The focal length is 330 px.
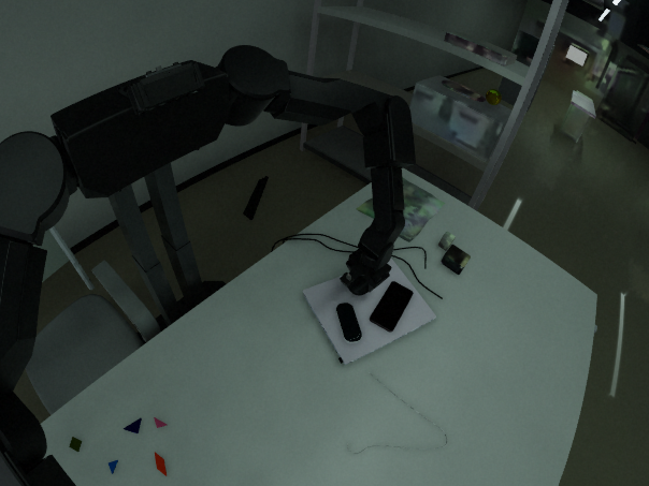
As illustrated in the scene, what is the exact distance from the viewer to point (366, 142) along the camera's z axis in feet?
2.482

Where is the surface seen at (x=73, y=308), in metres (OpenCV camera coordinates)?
(-1.036, 0.271, 1.079)

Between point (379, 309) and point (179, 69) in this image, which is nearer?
point (179, 69)

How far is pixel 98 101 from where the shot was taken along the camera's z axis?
1.196 ft

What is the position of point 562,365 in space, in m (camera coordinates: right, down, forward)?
(0.773, 0.398, 0.833)

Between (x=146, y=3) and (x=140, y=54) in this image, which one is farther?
(x=140, y=54)

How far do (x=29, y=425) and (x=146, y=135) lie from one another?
17.74 inches

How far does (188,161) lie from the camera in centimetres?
217.0

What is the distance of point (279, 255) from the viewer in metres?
1.015

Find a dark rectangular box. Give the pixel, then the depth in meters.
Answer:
[459,256], 1.037 meters

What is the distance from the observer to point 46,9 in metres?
0.854

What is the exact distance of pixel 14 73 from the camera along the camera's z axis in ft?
2.988

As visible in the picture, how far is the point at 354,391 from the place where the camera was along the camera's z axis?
2.477ft

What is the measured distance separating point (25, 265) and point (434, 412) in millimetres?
876

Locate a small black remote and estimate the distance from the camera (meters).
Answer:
(348, 310), 0.871 meters

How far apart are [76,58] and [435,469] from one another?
2150 millimetres

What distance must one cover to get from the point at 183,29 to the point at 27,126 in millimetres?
1017

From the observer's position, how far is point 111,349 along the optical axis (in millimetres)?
1007

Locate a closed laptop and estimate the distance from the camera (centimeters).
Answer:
(420, 314), 90.3 centimeters

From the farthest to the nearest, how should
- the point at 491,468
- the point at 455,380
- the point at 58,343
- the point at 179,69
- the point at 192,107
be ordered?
the point at 58,343
the point at 455,380
the point at 491,468
the point at 192,107
the point at 179,69

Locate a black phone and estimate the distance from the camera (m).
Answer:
[389,321], 0.869 m
